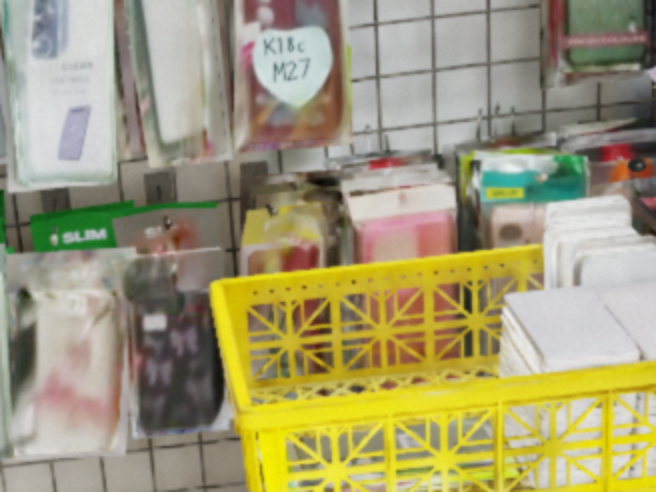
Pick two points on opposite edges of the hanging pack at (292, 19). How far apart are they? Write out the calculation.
True size ~ 9.9 cm
Edge pixels: (236, 22), (347, 18)
Apparent size = sqrt((347 - 236)**2 + (22 - 18)**2) = 111 px
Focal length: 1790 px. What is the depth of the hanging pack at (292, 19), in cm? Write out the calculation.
Distance = focal length * true size / apparent size = 1790 * 9.9 / 111 = 159.6 cm
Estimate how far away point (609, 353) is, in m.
1.37
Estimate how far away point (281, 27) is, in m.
1.57
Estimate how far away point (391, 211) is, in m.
1.68
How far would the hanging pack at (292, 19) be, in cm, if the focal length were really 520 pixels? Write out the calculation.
Distance = focal length * true size / apparent size = 520 * 9.9 / 111 = 46.4 cm
